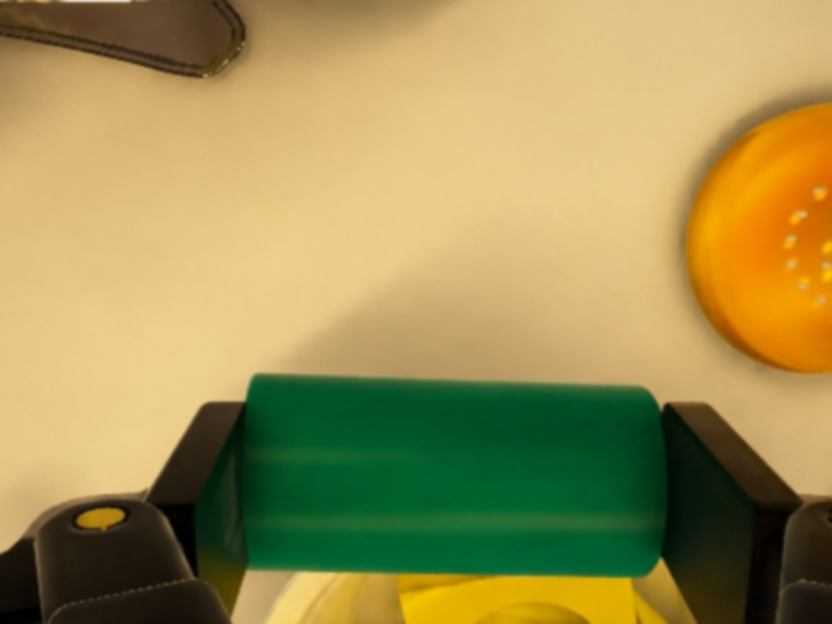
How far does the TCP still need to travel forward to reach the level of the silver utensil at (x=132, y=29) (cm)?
Close to 12.0 cm.
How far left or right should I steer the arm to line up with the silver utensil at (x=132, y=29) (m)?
Something like 0.076 m to the left.
